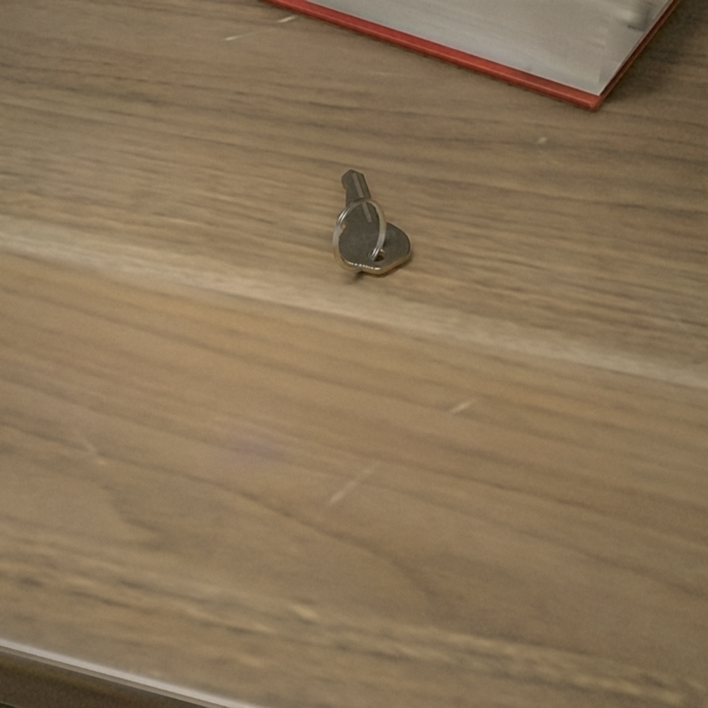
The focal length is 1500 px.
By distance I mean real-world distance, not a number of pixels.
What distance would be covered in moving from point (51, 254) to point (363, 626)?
138 millimetres

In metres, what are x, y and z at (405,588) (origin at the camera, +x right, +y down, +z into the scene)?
(0.011, 0.048, 0.309)

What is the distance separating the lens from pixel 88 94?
430mm

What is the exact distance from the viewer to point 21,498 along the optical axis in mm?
329

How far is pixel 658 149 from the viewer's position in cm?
40.5

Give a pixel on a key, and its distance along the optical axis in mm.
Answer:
(348, 254), 376 mm

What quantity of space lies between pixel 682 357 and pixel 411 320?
0.065 meters

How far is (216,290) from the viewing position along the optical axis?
372 mm

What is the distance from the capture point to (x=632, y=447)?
0.334 meters

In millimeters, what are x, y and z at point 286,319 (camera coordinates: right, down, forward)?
(-16, -8, 364)

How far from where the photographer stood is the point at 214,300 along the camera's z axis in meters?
0.370

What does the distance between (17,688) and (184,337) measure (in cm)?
9.3

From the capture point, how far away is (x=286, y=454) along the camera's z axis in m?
0.335

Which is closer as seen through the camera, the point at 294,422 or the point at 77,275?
the point at 294,422

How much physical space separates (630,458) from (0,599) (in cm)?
13.9

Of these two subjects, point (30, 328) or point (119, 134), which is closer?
point (30, 328)

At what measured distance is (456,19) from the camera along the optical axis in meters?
0.428

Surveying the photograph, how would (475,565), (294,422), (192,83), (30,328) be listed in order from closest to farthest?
(475,565) → (294,422) → (30,328) → (192,83)
